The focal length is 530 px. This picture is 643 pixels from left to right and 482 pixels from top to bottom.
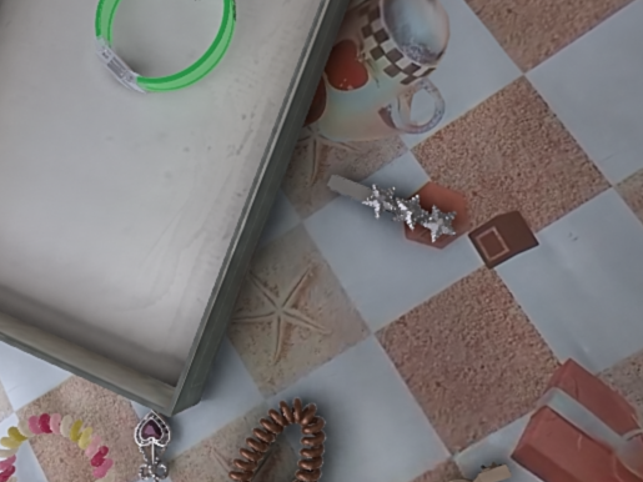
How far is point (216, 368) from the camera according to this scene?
27.0 cm

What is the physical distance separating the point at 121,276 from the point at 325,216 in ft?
0.381

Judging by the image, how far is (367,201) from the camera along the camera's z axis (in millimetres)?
261

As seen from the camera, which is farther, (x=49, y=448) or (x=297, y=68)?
(x=49, y=448)

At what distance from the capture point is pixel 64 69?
30.3cm

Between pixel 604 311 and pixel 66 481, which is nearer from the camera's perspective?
pixel 604 311

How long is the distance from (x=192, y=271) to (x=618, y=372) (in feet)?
0.688

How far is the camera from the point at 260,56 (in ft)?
0.941

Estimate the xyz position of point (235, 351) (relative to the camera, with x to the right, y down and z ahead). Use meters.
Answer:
(-0.046, 0.058, 0.270)

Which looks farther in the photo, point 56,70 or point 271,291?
point 56,70

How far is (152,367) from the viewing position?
0.272m

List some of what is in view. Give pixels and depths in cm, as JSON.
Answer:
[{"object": "beige hair clip", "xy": [481, 480], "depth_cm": 24.0}, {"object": "silver star hair clip", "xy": [406, 214], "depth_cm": 25.7}, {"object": "silver heart accessory", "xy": [147, 433], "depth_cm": 26.2}]

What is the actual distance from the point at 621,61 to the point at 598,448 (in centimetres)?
17.9

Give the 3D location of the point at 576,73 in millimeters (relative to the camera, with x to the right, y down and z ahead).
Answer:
(121, -80, 265)

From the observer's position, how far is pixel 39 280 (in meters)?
0.288

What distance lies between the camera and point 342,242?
10.65 inches

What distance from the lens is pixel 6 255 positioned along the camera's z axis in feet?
0.960

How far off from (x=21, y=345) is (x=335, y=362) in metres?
0.155
